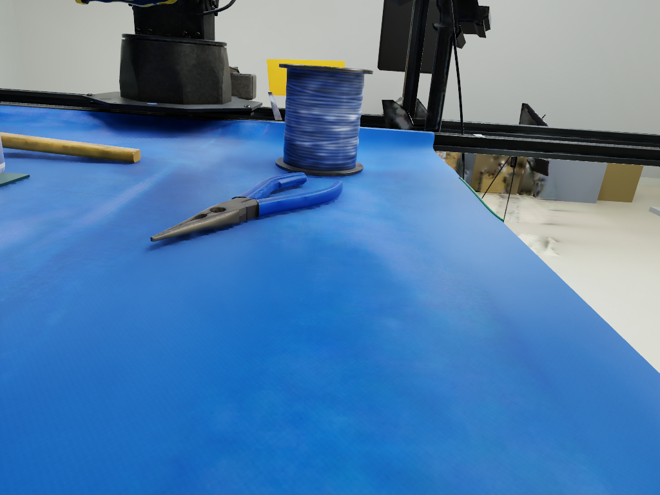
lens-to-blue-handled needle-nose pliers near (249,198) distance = 28.4 cm
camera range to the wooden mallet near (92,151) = 38.5 cm
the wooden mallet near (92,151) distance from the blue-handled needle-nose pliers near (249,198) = 18.5 cm
